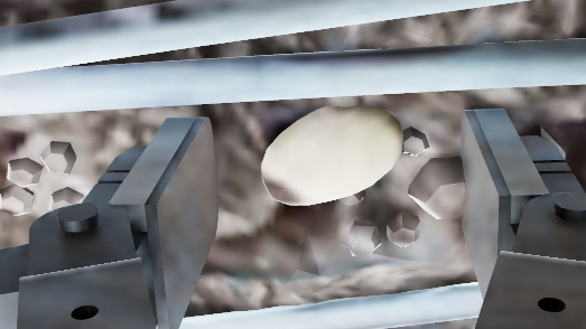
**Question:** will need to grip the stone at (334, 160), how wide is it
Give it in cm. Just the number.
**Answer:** 1.5

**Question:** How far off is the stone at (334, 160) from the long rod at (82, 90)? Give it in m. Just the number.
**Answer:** 0.042

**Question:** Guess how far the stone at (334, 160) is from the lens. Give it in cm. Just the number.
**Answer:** 14.9

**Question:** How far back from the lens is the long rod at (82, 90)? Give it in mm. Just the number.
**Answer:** 147

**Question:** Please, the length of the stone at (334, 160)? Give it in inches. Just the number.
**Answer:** 1.0

